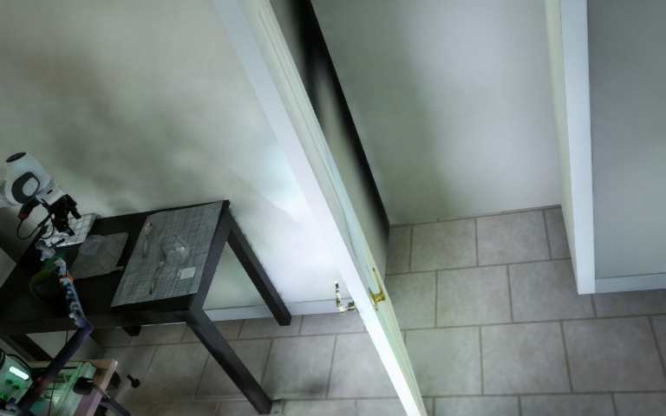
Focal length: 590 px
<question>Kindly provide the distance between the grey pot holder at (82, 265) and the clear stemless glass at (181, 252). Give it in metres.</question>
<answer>0.49</answer>
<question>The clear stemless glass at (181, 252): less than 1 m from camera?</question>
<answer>no</answer>
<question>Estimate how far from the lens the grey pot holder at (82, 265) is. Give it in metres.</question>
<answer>2.20</answer>
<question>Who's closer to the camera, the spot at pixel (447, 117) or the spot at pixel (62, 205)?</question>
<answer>spot at pixel (62, 205)</answer>
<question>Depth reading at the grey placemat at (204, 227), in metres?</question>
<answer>2.15</answer>
